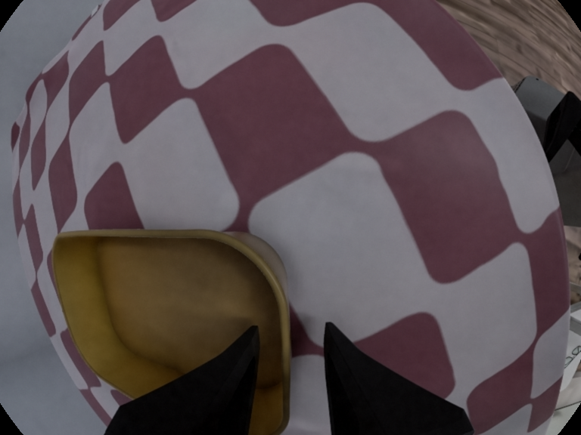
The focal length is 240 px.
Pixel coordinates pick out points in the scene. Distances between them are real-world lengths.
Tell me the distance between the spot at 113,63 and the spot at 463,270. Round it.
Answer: Around 12 inches.
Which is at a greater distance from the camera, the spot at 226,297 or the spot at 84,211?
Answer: The spot at 84,211 is farther.
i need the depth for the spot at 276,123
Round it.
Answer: Its depth is about 5 inches.
